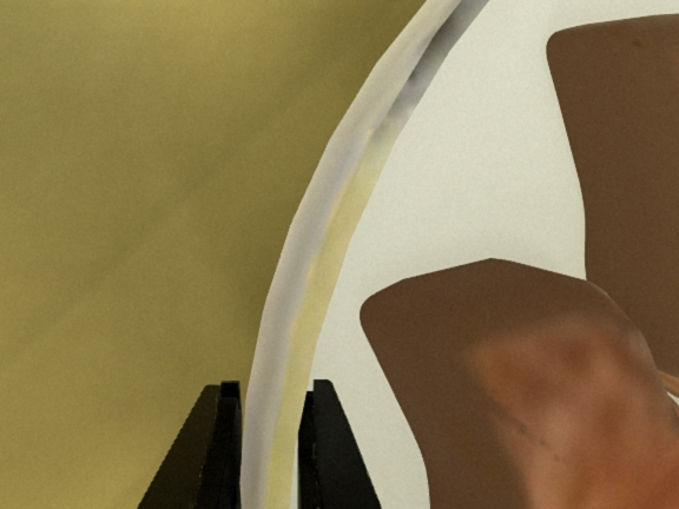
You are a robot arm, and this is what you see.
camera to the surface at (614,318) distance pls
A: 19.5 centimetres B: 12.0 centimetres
B
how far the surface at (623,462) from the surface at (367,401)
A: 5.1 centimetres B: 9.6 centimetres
A
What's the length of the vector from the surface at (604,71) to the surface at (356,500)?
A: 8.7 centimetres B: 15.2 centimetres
A
